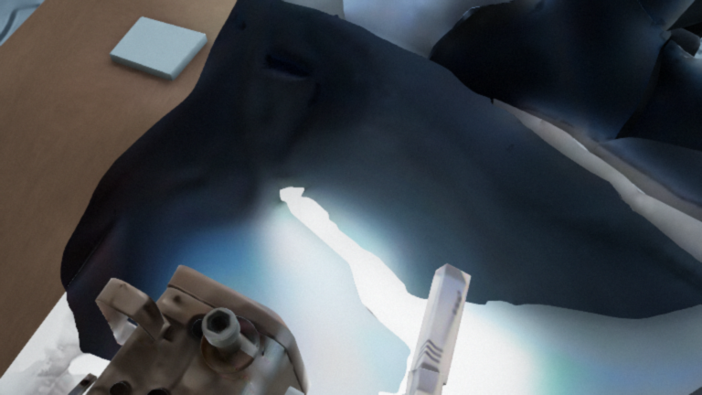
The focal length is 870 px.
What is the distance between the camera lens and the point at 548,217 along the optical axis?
23.44 inches

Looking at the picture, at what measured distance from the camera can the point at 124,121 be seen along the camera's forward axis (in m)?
1.027

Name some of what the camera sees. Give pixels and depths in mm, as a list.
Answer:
- machine lamp [427,376]: 454 mm
- screw [218,326]: 381 mm

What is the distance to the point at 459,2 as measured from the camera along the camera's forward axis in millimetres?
693

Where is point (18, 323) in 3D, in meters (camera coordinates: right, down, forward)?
(-0.348, 0.132, 0.910)

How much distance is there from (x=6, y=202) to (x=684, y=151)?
0.730 metres

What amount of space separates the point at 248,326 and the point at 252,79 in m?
0.342

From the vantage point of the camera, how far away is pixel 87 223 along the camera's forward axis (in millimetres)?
701

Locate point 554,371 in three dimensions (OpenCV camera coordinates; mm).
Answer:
(139, 119, 593)

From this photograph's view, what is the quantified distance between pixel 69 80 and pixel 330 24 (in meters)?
0.481

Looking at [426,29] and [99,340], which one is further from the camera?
[426,29]

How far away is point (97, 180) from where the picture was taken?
989mm

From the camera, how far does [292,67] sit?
71.1 centimetres

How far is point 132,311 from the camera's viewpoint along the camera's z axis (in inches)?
15.35

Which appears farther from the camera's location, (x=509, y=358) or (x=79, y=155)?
(x=79, y=155)

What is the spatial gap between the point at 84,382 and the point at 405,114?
1.117 ft

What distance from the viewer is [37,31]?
1103mm

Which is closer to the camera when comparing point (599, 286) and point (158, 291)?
point (599, 286)
